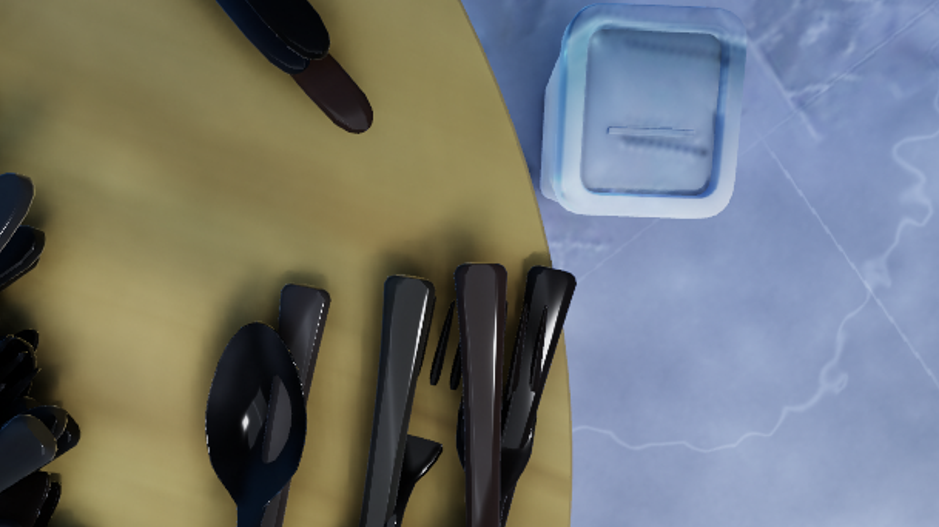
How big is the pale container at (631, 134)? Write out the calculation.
Actual size ≈ 25.3 cm
Opposite edges: (637, 217), (649, 4)
Size in the image = √((649 − 637)² + (217 − 4)²) = 213 px
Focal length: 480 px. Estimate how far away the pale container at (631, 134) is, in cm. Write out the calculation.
Depth = focal length × actual size ÷ size in the image = 480 × 25.3 ÷ 213 = 57.0 cm
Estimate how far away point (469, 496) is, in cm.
12.9
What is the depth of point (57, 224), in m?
0.133
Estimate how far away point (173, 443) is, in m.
0.139
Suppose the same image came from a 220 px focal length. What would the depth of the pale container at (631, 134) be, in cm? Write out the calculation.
Depth = focal length × actual size ÷ size in the image = 220 × 25.3 ÷ 213 = 26.1 cm
